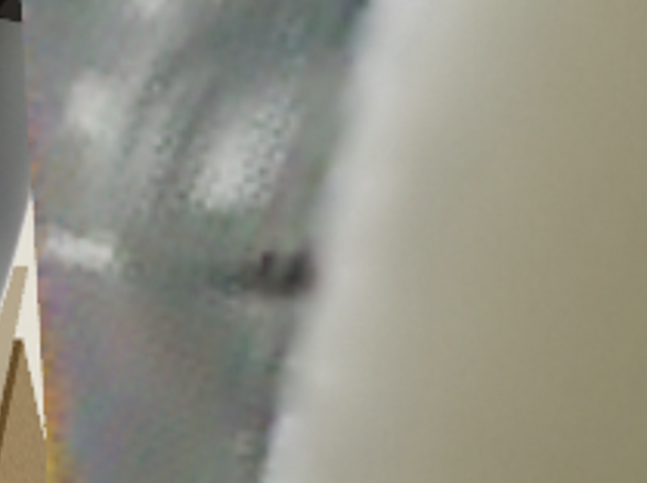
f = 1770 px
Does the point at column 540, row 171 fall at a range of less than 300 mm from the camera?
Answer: yes
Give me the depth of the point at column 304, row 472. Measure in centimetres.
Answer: I'd say 17.1 cm.
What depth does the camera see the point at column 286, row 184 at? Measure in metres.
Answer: Maybe 0.164 m.
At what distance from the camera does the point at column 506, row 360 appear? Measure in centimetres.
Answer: 16.7 cm from the camera.
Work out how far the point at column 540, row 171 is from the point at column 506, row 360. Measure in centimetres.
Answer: 1.8 cm or so.
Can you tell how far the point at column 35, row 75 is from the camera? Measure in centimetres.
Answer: Maybe 16.3 cm.
